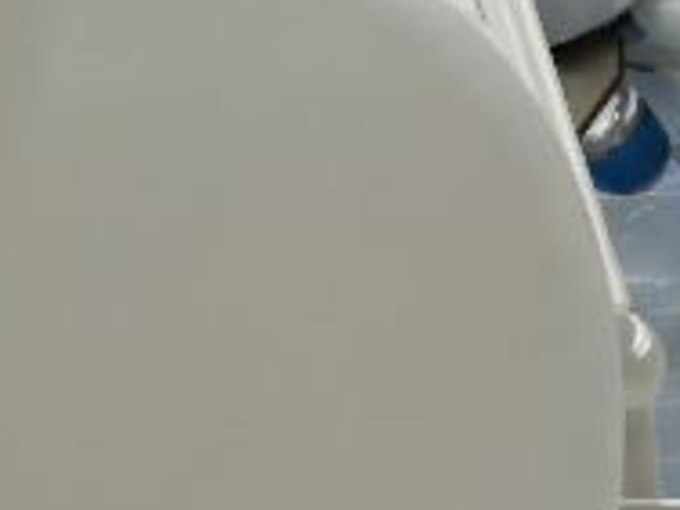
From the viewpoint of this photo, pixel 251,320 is 64.7 cm away.
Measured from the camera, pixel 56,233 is 62.9 cm away.
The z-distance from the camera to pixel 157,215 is 63.5 cm.
